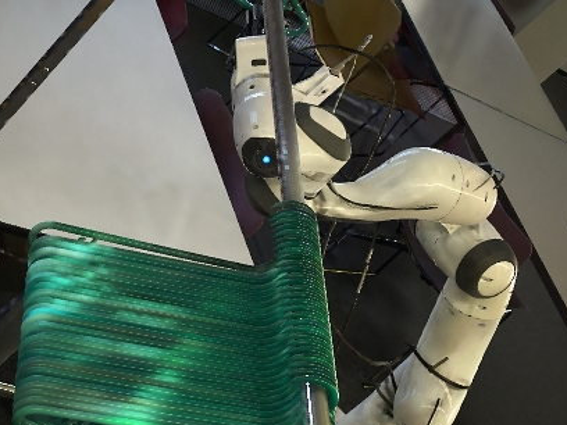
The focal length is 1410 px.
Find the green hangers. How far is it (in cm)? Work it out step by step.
Position in the image: (118, 379)
Endpoints: (15, 378), (333, 357)
Apparent size = sqrt((333 - 15)**2 + (378 - 357)**2) = 319 px
Physical size ~ 30.6 cm
Depth = focal length * physical size / apparent size = 1410 * 30.6 / 319 = 135.3 cm
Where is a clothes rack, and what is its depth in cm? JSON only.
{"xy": [49, 63], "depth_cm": 246.8}
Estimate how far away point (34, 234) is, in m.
1.507
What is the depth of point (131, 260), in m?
1.509
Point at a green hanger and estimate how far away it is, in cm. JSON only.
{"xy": [246, 268], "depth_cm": 154.9}
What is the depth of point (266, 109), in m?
1.958
